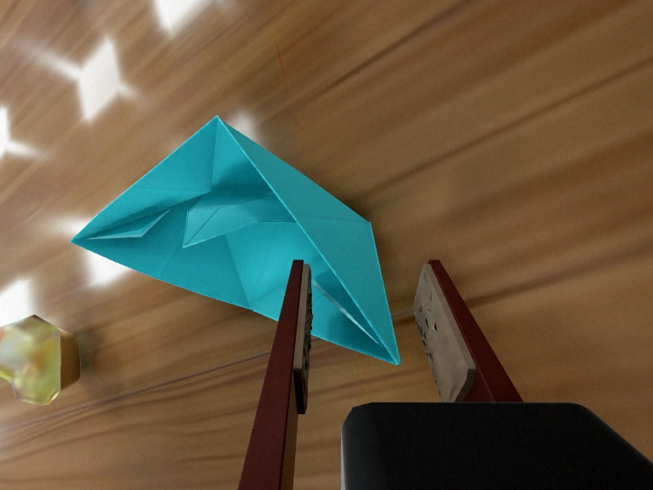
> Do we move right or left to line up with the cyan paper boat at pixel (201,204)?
Left
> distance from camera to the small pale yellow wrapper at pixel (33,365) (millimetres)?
Approximately 205 mm
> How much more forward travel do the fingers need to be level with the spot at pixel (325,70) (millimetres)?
Approximately 114 mm
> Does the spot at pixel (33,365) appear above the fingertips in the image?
No
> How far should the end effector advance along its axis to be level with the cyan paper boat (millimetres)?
Approximately 56 mm
